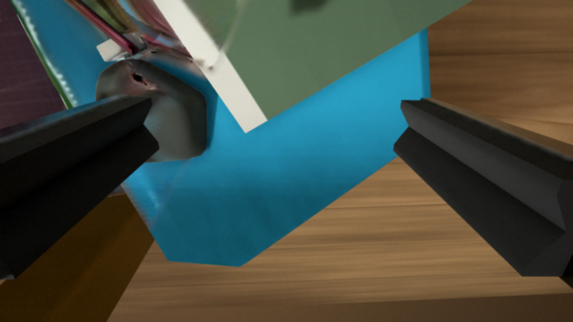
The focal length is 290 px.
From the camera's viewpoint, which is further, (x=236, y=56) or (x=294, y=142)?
(x=294, y=142)

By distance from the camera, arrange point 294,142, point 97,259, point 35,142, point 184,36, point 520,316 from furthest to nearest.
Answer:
point 520,316, point 97,259, point 294,142, point 184,36, point 35,142

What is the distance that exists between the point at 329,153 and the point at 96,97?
0.141 m

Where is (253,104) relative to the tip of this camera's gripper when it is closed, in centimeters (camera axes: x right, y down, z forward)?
(-1.6, -1.3, 4.8)

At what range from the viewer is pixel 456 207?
0.243ft

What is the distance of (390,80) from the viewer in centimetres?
17.7

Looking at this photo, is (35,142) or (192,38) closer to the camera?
(35,142)

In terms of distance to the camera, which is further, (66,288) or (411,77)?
(66,288)

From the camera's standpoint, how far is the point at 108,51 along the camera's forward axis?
0.526ft

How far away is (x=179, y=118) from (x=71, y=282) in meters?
0.592

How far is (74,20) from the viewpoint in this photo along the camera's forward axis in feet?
0.525

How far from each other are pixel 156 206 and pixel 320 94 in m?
0.139

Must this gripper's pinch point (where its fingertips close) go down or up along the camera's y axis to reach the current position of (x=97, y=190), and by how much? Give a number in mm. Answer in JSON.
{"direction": "down", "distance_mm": 28}

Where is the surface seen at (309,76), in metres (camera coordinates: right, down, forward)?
(0.014, -0.049, 0.170)

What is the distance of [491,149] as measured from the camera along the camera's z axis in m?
0.062

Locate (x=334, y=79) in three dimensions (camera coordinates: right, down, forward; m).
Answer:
(0.029, -0.048, 0.172)

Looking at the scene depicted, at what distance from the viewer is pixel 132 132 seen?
0.101m

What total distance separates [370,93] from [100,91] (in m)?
0.154

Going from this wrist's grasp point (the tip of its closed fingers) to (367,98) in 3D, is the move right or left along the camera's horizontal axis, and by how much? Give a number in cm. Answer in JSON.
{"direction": "right", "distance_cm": 5.4}

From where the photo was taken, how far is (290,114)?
184mm

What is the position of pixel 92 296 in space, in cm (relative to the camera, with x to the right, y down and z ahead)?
(-40.0, 28.0, 60.3)

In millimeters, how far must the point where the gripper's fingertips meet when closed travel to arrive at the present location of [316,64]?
57

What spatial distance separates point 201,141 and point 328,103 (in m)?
0.083

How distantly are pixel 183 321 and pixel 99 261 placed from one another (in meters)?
0.941

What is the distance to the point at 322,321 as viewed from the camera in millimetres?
1426

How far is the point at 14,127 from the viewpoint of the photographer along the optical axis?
0.065 m

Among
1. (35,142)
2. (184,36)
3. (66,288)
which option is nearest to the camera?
(35,142)
